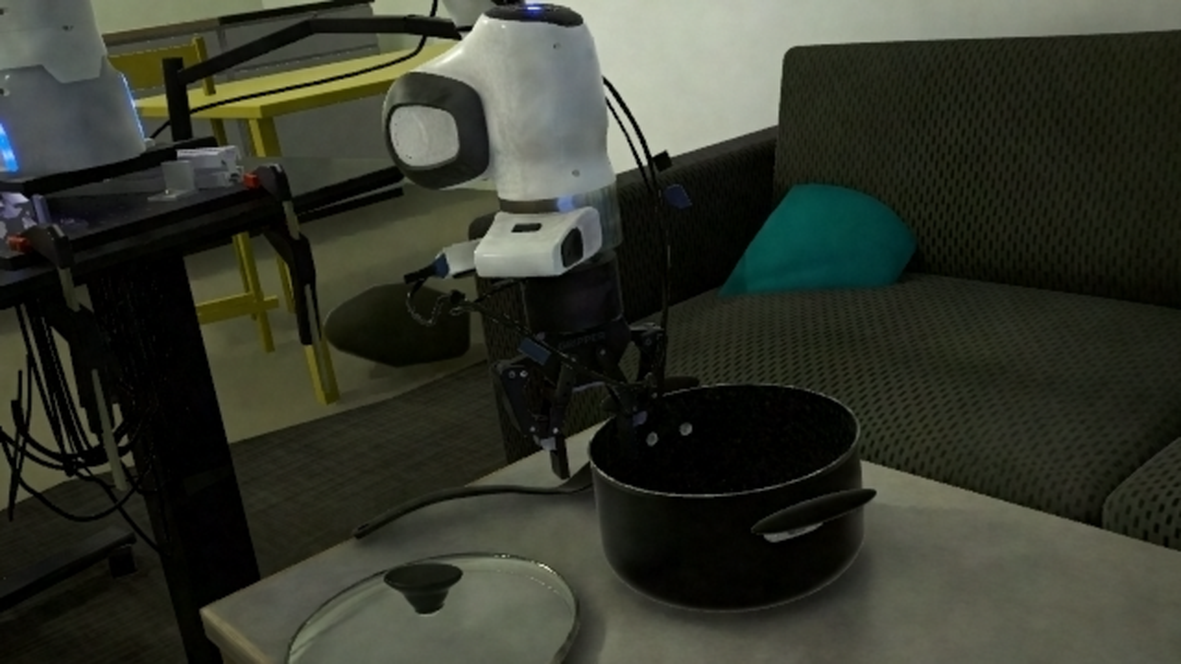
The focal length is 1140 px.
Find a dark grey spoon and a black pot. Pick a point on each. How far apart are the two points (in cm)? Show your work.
Dark grey spoon: at (580, 476), depth: about 115.8 cm
Black pot: at (751, 495), depth: about 84.6 cm
Gap in the image plane: about 13.2 cm
Depth gap = 115.8 - 84.6 = 31.2 cm
Distance = sqrt(gap in the image plane^2 + depth gap^2) = sqrt(13.2^2 + 31.2^2) = 33.9 cm
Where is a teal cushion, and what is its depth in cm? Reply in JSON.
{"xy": [842, 224], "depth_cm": 168.0}
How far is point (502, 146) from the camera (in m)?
0.815
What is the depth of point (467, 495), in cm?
110.6
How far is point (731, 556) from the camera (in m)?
0.862
